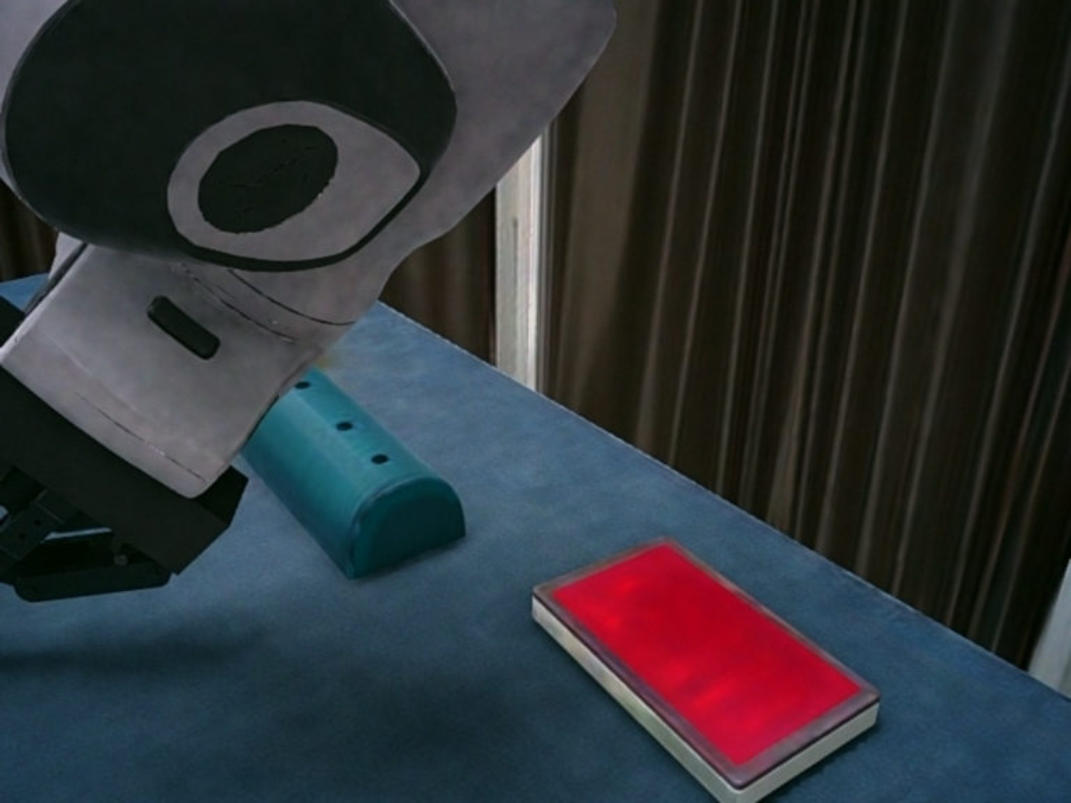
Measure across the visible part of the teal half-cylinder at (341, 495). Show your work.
Actual size ≈ 6.2 cm
Edges: (305, 530), (401, 440)
Size in pixels = √((401 - 305)² + (530 - 440)²) = 132 px
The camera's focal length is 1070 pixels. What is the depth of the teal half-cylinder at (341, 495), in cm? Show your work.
Depth = focal length · actual size / size in pixels = 1070 · 6.2 / 132 = 50.3 cm
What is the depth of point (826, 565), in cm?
48.8
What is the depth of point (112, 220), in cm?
22.2
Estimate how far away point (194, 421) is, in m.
0.285
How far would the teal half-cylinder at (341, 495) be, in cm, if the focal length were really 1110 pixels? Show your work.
Depth = focal length · actual size / size in pixels = 1110 · 6.2 / 132 = 52.1 cm
